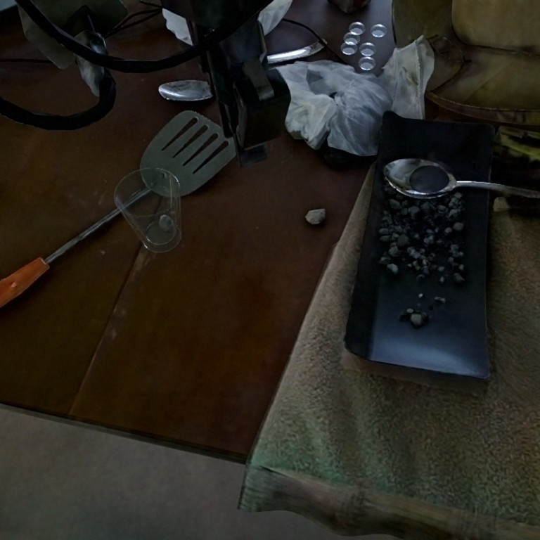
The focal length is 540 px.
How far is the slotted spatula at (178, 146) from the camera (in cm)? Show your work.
Actual size ≈ 6.9 cm
Edge pixels: (160, 131), (213, 175)
Apparent size = √((213 − 160)² + (175 − 131)²) = 69 px
Distance = focal length × actual size / apparent size = 540 × 6.9 / 69 = 54.0 cm
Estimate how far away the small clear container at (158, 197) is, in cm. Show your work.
Actual size ≈ 7.2 cm
Edge pixels: (146, 168), (148, 249)
Apparent size = √((148 − 146)² + (249 − 168)²) = 81 px
Distance = focal length × actual size / apparent size = 540 × 7.2 / 81 = 48.0 cm
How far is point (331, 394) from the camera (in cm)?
40.5
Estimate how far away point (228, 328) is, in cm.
44.1
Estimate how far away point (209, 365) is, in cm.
42.3
